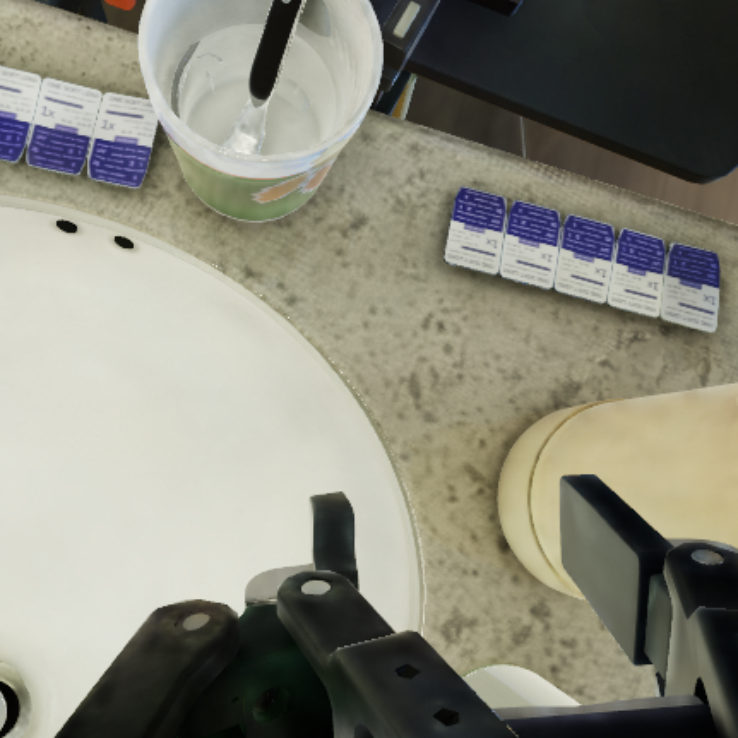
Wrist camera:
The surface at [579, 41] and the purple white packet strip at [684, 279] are 14.5 cm apart.
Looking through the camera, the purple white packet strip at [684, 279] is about 42.2 cm away.
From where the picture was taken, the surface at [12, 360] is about 47.0 cm away.
